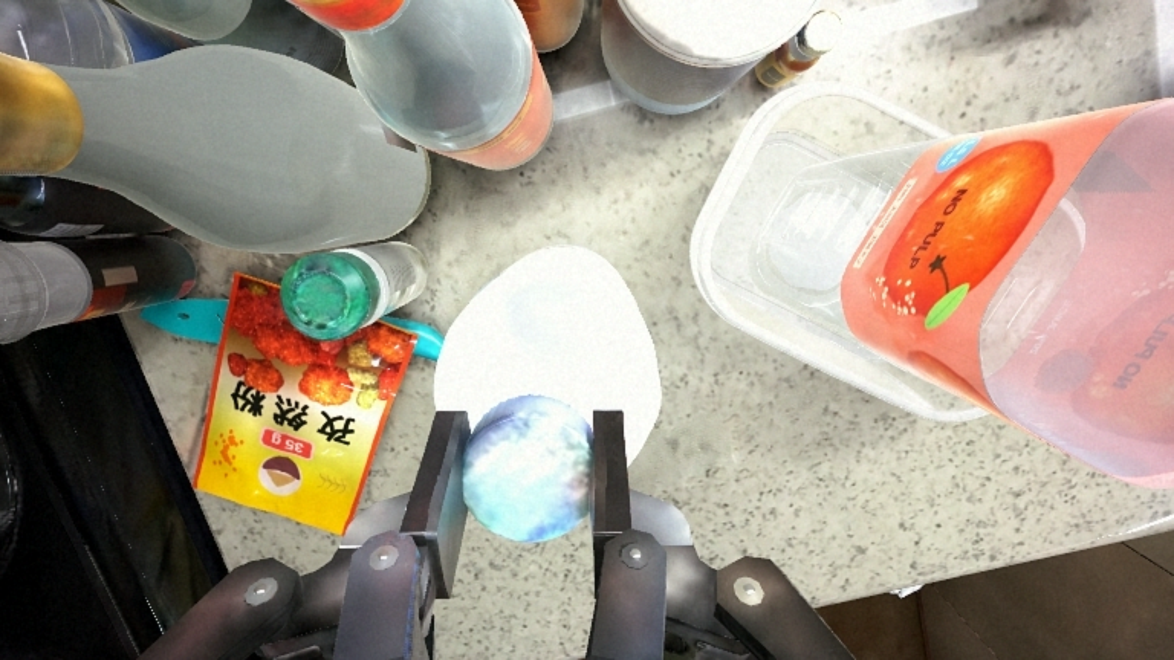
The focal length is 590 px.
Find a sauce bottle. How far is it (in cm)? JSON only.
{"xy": [499, 103], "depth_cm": 21.2}
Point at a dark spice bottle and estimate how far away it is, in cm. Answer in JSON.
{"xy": [135, 280], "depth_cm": 32.3}
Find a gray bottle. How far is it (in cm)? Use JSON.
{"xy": [225, 119], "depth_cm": 19.0}
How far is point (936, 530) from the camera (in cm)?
41.7
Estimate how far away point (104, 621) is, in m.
0.38
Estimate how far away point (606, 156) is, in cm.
36.4
